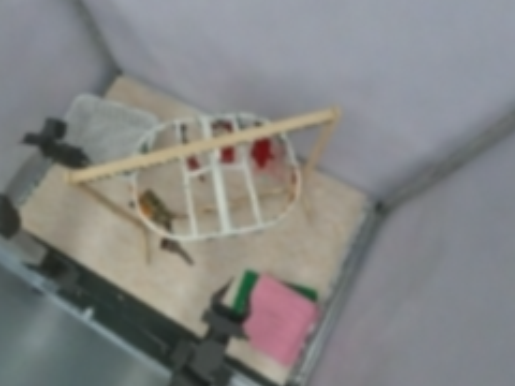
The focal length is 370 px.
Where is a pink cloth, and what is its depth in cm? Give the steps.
Position in the image: (273, 316)
Edges: (259, 350), (293, 289)
Span in pixels = √((293 - 259)² + (350 - 289)²) = 70 px
Physical span ≈ 21.9 cm
Depth = focal length · physical span / span in pixels = 370 · 21.9 / 70 = 115.8 cm
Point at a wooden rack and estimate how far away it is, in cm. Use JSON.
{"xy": [269, 131], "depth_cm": 79.7}
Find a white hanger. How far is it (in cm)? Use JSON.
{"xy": [144, 217], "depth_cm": 85.3}
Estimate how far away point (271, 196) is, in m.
1.359
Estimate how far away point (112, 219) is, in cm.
136.5
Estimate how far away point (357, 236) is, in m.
1.377
